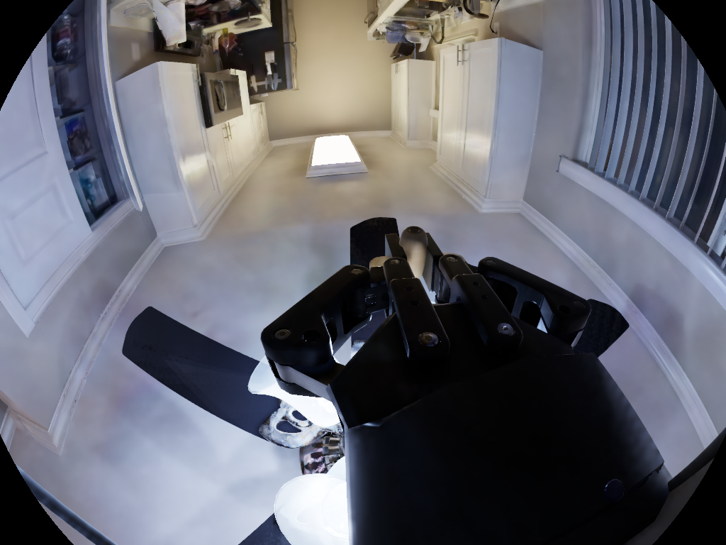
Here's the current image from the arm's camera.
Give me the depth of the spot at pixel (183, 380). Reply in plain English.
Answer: The camera sees the spot at pixel (183, 380) at a depth of 42.7 centimetres.
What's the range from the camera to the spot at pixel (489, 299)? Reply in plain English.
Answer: The spot at pixel (489, 299) sits 8.9 centimetres from the camera.
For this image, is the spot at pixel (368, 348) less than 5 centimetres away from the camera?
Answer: No.
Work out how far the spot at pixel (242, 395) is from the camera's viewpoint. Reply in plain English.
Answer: From the viewpoint of this photo, the spot at pixel (242, 395) is 41.4 centimetres away.
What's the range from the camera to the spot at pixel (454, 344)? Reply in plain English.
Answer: Along the camera's viewing axis, the spot at pixel (454, 344) is 8.1 centimetres out.
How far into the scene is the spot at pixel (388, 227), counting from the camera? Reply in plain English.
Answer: In this image, the depth of the spot at pixel (388, 227) is roughly 79.2 centimetres.
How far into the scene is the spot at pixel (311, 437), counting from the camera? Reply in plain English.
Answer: The spot at pixel (311, 437) has a depth from the camera of 36.6 centimetres.
